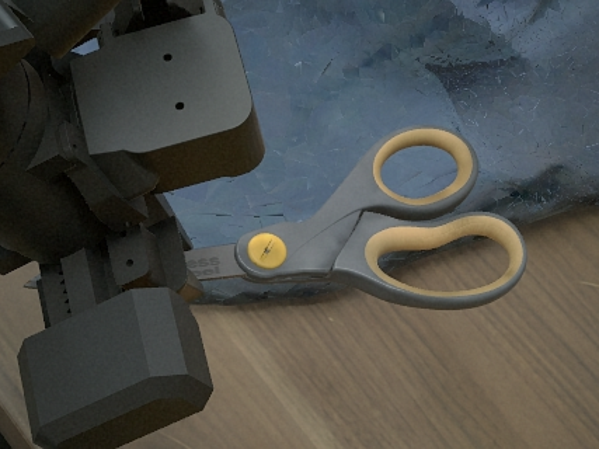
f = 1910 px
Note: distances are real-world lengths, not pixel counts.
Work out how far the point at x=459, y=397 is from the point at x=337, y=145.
0.134 meters.
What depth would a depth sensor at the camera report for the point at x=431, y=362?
0.918 meters.
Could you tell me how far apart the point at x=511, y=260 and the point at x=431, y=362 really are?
0.153 meters.
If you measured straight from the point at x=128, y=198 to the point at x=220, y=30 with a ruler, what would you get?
0.065 meters.
